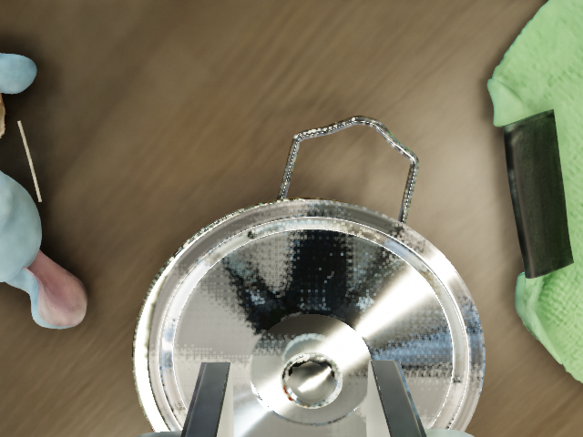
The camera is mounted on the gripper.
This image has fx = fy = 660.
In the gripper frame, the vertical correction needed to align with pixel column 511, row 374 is 25 millimeters down.
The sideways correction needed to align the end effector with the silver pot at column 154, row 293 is 41 millimeters left.
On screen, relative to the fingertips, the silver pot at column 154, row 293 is higher.
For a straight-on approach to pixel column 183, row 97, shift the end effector 36 millimeters left and 69 millimeters up.
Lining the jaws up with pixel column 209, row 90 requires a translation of 27 millimeters left and 71 millimeters up.
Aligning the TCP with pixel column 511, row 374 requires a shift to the right.
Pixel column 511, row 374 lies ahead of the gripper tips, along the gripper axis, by 58 millimeters.
